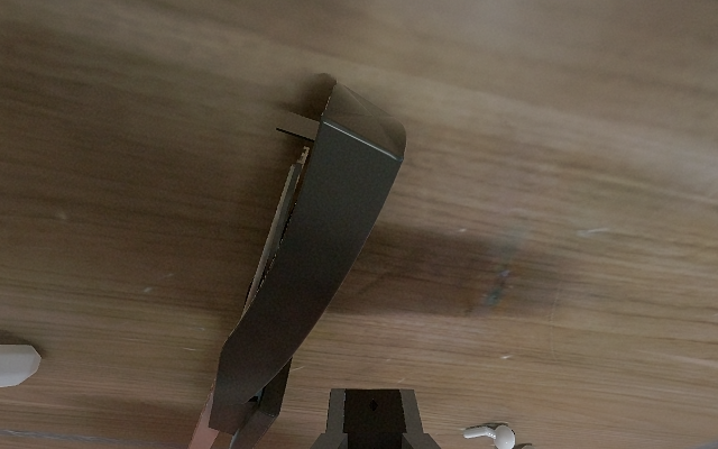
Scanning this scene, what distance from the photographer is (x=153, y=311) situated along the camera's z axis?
0.494ft

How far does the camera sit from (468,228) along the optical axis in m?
0.113

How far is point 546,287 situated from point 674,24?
10.0 centimetres

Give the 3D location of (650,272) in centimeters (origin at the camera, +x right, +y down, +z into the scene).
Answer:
(12.6, 2.1, 12.6)

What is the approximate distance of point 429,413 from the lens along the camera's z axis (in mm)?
222

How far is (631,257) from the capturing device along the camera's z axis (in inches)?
4.75

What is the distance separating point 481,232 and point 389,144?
0.070 meters

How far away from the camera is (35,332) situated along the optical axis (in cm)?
16.5

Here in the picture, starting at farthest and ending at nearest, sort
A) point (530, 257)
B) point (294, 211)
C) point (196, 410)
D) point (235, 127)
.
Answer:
point (196, 410)
point (530, 257)
point (235, 127)
point (294, 211)

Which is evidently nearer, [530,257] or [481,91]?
[481,91]

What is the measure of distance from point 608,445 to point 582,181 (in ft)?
0.975

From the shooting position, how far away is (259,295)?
8.7 cm

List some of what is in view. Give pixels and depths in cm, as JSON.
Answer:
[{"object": "white earbud", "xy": [502, 441], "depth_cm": 22.1}]

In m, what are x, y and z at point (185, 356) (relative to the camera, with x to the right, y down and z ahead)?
(-0.106, 0.081, 0.178)

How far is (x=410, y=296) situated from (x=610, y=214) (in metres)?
0.085

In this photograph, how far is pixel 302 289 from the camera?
0.086 metres

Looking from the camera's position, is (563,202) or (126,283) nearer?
(563,202)

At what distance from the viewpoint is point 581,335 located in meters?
0.155
